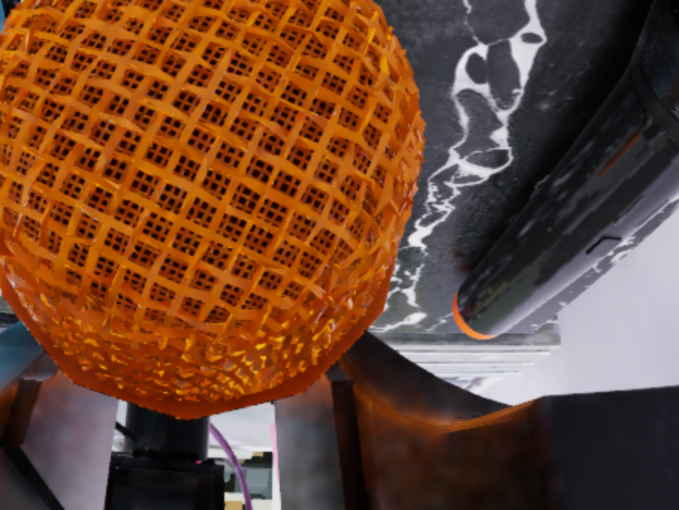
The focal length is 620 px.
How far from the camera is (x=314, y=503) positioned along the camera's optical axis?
3.50 inches

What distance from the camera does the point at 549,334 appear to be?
0.462m

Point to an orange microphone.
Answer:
[205, 114]

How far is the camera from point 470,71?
0.598ft

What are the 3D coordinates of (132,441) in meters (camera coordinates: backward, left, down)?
(-0.400, 0.139, 0.131)

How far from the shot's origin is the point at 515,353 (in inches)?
18.57

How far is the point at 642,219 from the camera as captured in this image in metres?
0.185

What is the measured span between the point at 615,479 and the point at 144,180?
0.122ft

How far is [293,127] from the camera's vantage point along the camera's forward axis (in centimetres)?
4.3

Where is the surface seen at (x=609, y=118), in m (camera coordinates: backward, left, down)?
(-0.169, -0.080, -0.038)

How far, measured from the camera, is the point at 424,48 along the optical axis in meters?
0.173

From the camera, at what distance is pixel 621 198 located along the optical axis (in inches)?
6.98

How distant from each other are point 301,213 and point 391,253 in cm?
1.5
